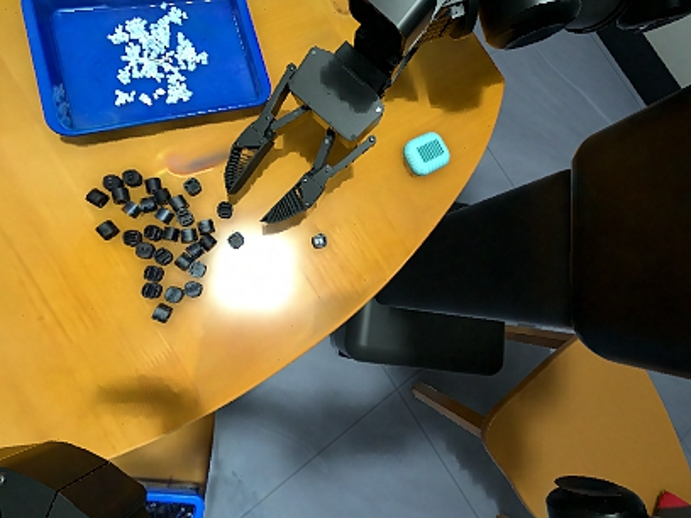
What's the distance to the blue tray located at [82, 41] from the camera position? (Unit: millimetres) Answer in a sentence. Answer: The camera depth at the blue tray located at [82, 41] is 335 mm.
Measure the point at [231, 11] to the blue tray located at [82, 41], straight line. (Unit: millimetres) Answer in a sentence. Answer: A straight line from the point at [231, 11] to the blue tray located at [82, 41] would be 162 mm long.
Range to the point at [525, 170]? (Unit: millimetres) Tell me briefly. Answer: The point at [525, 170] sits 1390 mm from the camera.
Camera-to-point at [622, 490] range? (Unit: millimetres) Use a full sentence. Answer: The distance from the camera to the point at [622, 490] comes out to 352 mm.
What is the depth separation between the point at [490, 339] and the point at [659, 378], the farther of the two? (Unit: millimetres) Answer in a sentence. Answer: Taking the point at [490, 339] as the reference, the point at [659, 378] is farther away by 458 mm.
